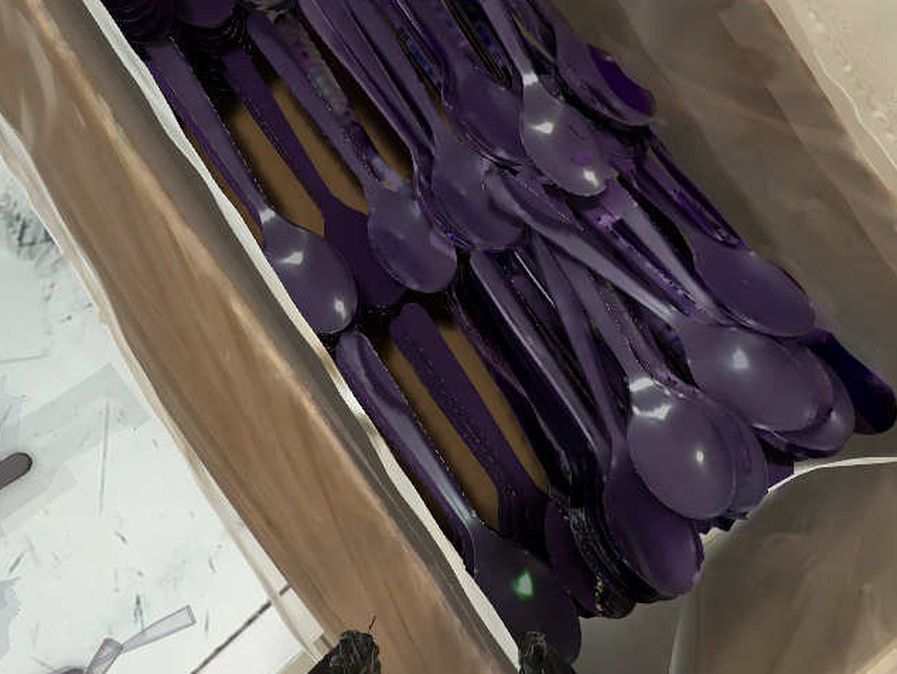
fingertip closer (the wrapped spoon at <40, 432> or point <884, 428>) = point <884, 428>
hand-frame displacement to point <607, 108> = 61 mm to the right, 87 mm up, 220 mm forward
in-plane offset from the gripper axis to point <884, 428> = 156 mm to the right, 23 mm down
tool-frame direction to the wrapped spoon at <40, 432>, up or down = down
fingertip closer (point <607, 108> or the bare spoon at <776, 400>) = the bare spoon at <776, 400>
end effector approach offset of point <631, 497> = 140 mm
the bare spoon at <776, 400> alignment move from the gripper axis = 120 mm to the right, 16 mm down
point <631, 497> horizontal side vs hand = right
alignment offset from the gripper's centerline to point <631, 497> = 65 mm to the right, 49 mm down
